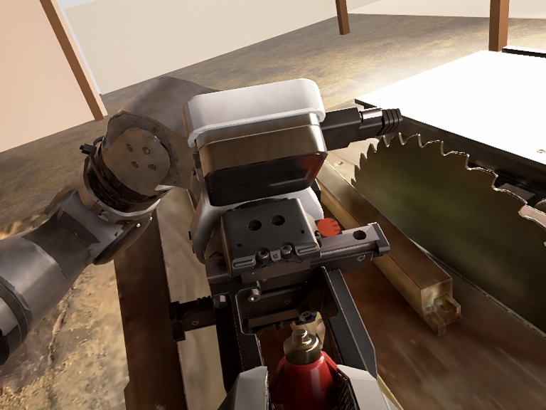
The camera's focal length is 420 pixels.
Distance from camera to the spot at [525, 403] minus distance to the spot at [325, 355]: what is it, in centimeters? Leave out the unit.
20
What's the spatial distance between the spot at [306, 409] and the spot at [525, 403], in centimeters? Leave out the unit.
29
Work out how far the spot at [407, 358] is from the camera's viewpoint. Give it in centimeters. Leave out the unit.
38
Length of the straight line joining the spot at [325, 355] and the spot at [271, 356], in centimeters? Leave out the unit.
31
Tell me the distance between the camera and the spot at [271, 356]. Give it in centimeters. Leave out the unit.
42
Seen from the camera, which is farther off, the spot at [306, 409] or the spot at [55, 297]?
spot at [55, 297]
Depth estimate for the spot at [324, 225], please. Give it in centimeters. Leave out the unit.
18
